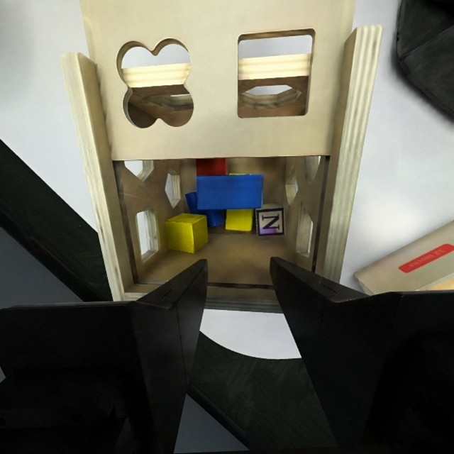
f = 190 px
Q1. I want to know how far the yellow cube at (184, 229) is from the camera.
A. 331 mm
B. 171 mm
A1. B

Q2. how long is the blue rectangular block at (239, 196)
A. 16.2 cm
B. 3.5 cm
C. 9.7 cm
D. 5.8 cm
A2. D

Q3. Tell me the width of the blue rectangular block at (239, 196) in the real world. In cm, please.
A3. 2.9 cm

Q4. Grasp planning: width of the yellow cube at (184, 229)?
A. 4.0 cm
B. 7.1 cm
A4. A

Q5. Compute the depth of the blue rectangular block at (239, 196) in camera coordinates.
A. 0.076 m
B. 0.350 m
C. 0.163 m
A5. C

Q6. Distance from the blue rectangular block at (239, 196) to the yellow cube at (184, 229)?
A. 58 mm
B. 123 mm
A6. A

